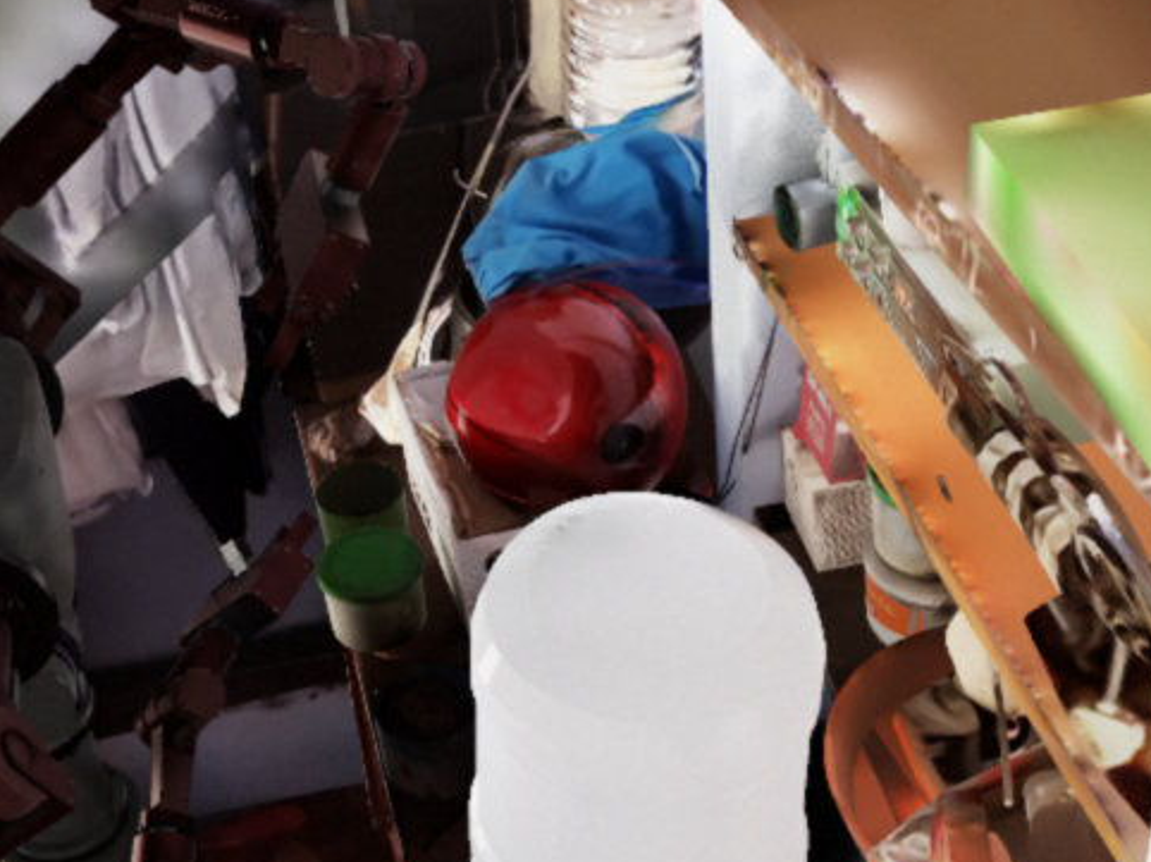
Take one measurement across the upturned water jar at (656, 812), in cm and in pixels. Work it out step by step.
Actual size ≈ 22.3 cm
Endpoints: (470, 811), (804, 814)
Size in the image = √((804 − 470)² + (814 − 811)²) = 334 px
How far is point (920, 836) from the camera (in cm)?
147.6
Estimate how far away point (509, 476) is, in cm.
202.9
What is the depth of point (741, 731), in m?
1.18
